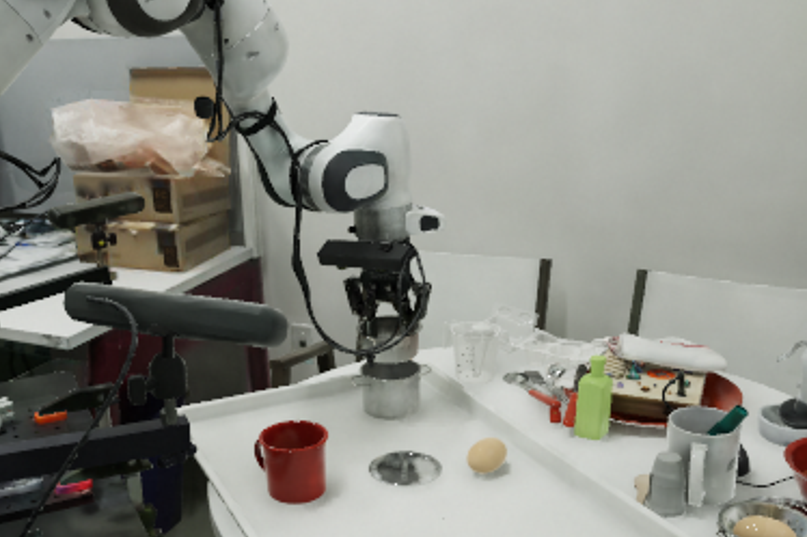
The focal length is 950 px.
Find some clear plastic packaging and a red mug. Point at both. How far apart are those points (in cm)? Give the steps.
Clear plastic packaging: at (559, 352), depth ≈ 161.9 cm
Red mug: at (283, 445), depth ≈ 129.1 cm
Difference across the image ≈ 48.8 cm
Depth difference = 161.9 − 129.1 = 32.8 cm
Straight-line distance = √(difference across the image² + depth difference²) = √(48.8² + 32.8²) = 58.8 cm
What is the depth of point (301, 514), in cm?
121.4
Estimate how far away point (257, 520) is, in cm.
120.6
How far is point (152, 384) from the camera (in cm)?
72.7
